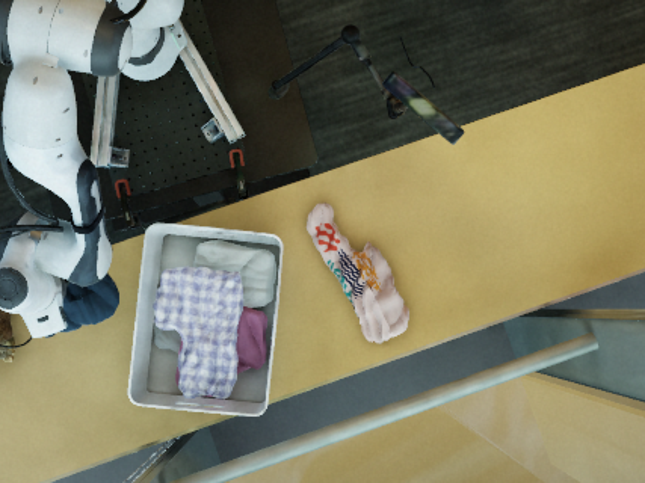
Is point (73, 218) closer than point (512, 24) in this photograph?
Yes

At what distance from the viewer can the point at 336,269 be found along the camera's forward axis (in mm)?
2063

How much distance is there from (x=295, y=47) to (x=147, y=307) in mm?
1206

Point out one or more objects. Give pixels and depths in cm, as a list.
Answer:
- purple checkered cloth (186, 305): 197.7 cm
- magenta pink cloth (254, 331): 203.5 cm
- pale pink patterned cloth (370, 299): 203.6 cm
- white cloth (240, 257): 202.0 cm

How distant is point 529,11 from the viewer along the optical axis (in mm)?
2916

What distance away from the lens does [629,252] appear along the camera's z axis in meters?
2.109

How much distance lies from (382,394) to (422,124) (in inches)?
33.26

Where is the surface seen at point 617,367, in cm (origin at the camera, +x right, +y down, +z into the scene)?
(59.0, 25.3, 184.0)

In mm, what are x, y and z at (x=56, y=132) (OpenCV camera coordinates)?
(-401, -165, 1401)

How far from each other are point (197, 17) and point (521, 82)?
3.953 feet

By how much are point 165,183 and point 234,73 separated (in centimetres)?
29.9

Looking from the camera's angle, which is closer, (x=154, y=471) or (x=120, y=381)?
(x=154, y=471)

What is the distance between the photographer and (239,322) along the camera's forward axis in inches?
79.25

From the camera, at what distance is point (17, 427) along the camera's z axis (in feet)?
6.768

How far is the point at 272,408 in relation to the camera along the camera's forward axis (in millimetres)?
2785

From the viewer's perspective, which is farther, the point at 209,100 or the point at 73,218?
the point at 209,100

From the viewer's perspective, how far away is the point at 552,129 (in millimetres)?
2128

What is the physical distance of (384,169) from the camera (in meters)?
2.116
